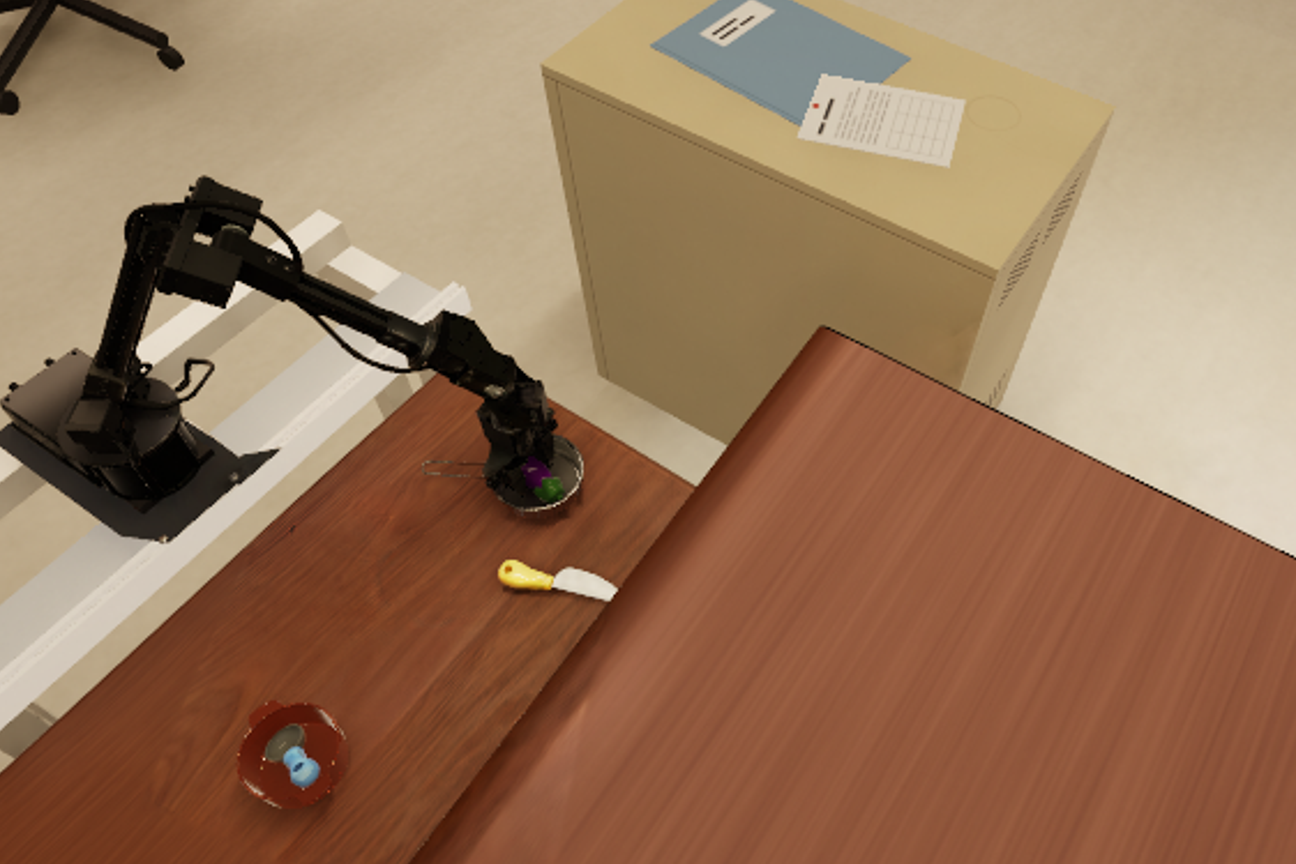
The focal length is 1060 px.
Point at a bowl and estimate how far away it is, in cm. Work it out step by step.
Position in the image: (261, 782)
Edges: (237, 754), (347, 754)
Apparent span = 347 - 237 = 110 px
True span ~ 9.1 cm
Depth = focal length * true span / apparent span = 1060 * 9.1 / 110 = 87.7 cm
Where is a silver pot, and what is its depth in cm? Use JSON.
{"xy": [526, 505], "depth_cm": 112.1}
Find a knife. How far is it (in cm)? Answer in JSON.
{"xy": [570, 581], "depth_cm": 106.4}
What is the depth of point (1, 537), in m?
1.837
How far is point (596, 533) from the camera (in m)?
1.105
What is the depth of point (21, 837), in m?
0.907
